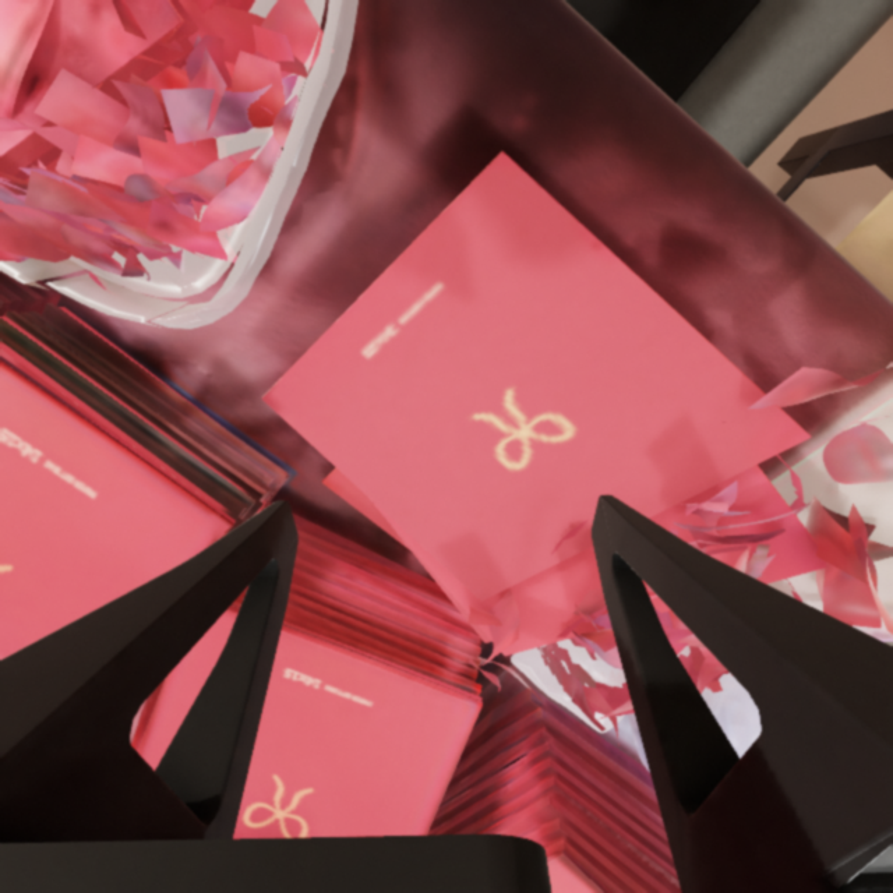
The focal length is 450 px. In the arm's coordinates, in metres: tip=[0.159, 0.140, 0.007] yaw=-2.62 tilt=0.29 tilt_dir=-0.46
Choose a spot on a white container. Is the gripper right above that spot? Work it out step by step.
White container: at (177, 282)
Spot straight below the gripper: (471, 432)
Error right in the image ≈ -0.144 m
Error up in the image ≈ 0.056 m
Image right, in the arm's axes = (cos(yaw), sin(yaw)) = (cos(-2.62), sin(-2.62)) = (-0.867, -0.498)
Image up, in the arm's axes = (-sin(yaw), cos(yaw)) = (0.498, -0.867)
Move = error right · image right + error up · image up = -0.144 · (-0.867, -0.498) + 0.056 · (0.498, -0.867) = (0.153, 0.023) m
New position = tip + move = (0.159, 0.140) + (0.153, 0.023) = (0.312, 0.163) m
Distance to move = √(0.153² + 0.023²) = 0.155 m
Lined up (within 0.02 m)? 0.155 ≥ 0.02, so no
